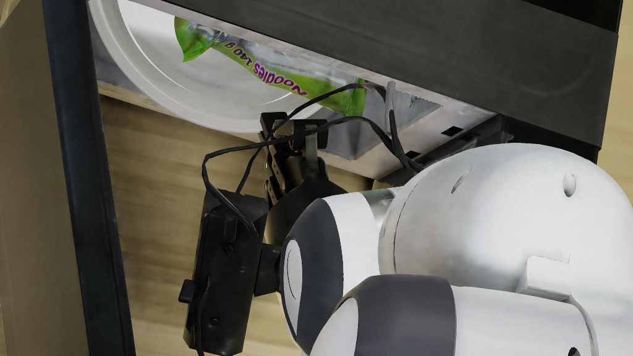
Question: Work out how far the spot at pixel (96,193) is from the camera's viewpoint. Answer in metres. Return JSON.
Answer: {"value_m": 1.19}

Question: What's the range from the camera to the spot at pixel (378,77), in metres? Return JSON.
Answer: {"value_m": 1.31}

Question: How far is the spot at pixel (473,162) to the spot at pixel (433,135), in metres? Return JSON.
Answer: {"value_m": 0.53}

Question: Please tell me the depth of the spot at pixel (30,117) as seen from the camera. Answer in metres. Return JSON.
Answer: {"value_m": 1.26}

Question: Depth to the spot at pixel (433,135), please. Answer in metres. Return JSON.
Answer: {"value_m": 1.41}

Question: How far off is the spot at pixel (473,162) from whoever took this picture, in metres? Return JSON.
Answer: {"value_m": 0.88}

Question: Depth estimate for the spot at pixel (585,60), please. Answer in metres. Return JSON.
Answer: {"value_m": 1.36}

